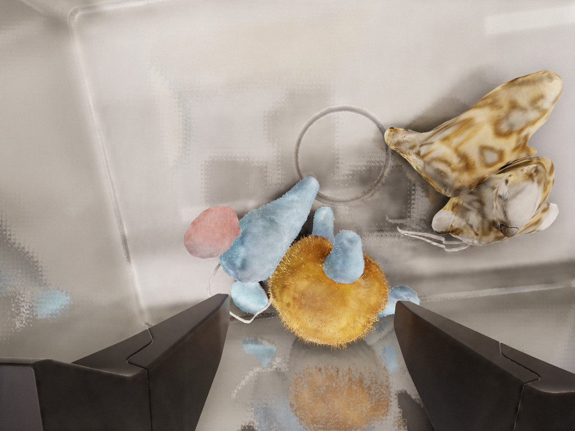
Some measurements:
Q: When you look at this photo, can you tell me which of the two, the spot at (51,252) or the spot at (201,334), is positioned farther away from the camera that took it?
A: spot at (51,252)
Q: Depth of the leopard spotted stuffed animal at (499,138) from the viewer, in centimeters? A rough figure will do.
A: 11
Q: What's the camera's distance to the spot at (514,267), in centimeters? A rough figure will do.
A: 14
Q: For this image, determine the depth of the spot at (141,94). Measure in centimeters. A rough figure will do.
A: 13
